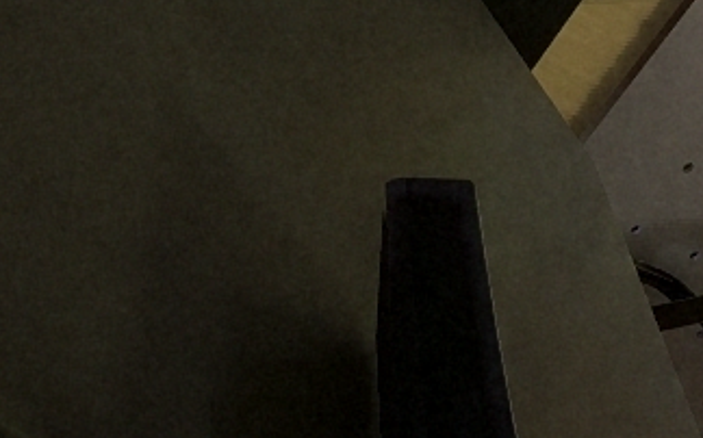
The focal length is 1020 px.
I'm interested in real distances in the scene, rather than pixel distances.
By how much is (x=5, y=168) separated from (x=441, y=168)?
10.3cm

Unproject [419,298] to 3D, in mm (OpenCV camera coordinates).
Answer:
(5, 6, 77)

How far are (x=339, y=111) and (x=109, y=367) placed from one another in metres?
0.07

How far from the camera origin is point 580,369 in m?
0.18

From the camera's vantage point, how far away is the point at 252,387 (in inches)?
3.13

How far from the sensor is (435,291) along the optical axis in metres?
0.08

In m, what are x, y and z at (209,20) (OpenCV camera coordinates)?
(-0.015, -0.021, 0.108)

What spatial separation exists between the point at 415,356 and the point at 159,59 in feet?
0.13

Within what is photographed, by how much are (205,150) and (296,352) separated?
0.065 feet

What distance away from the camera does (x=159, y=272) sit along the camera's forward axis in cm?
7.6

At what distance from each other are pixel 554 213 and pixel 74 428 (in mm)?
178

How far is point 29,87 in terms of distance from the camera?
0.07 m

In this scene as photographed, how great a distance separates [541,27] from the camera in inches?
12.77

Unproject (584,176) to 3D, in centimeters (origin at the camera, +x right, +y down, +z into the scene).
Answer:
(6.7, -1.2, 29.7)

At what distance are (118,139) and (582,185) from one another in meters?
0.22

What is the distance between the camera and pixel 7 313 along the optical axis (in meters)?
0.06

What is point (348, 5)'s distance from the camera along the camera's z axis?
0.527 ft

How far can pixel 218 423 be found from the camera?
7.3cm
